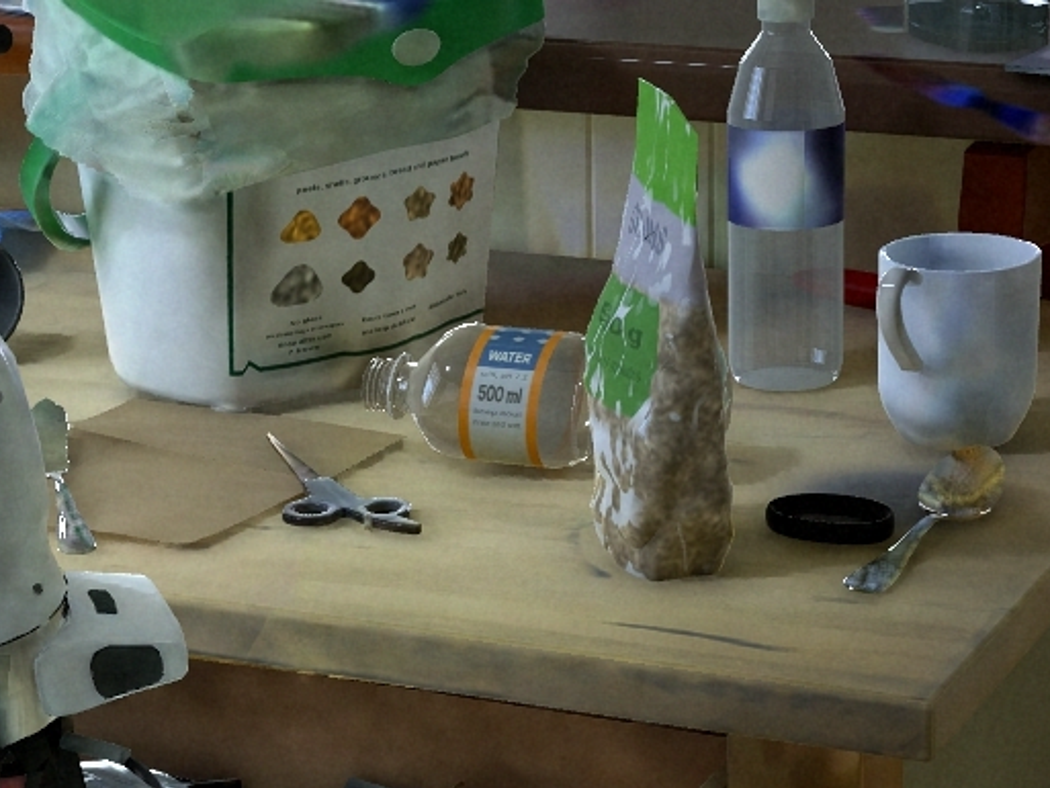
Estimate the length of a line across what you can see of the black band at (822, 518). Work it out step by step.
Real size: about 6.1 cm
Opposite edges: (765, 518), (895, 518)
Size in pixels = 895 - 765 = 130 px
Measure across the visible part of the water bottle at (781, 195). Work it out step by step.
Real size: about 6.2 cm
Opposite edges: (727, 195), (845, 195)
Size in pixels = 845 - 727 = 118 px
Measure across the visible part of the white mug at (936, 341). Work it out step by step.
Real size: about 7.9 cm
Opposite edges: (878, 341), (1037, 341)
Size in pixels = 1037 - 878 = 159 px
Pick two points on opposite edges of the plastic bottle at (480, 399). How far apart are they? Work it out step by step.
Real size: about 6.8 cm
Opposite edges: (475, 460), (487, 325)
Size in pixels = sqrt((487 - 475)^2 + (460 - 325)^2) = 136 px
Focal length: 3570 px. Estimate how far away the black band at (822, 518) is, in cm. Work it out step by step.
Distance from the camera = focal length * real size / size in pixels = 3570 * 6.1 / 130 = 167.5 cm
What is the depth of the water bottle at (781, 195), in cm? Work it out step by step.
Distance from the camera = focal length * real size / size in pixels = 3570 * 6.2 / 118 = 187.6 cm
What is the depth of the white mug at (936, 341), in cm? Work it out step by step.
Distance from the camera = focal length * real size / size in pixels = 3570 * 7.9 / 159 = 177.4 cm
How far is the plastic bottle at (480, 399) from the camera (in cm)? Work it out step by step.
Distance from the camera = focal length * real size / size in pixels = 3570 * 6.8 / 136 = 178.5 cm
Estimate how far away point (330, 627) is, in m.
1.602
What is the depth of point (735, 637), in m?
1.561
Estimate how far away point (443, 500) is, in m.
1.761
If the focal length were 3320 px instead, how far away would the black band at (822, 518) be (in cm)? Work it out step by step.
Distance from the camera = focal length * real size / size in pixels = 3320 * 6.1 / 130 = 155.8 cm
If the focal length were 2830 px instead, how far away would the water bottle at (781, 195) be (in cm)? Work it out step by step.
Distance from the camera = focal length * real size / size in pixels = 2830 * 6.2 / 118 = 148.7 cm
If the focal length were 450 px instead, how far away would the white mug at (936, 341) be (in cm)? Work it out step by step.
Distance from the camera = focal length * real size / size in pixels = 450 * 7.9 / 159 = 22.4 cm
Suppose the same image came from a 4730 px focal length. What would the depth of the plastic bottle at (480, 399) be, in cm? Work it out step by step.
Distance from the camera = focal length * real size / size in pixels = 4730 * 6.8 / 136 = 236.5 cm
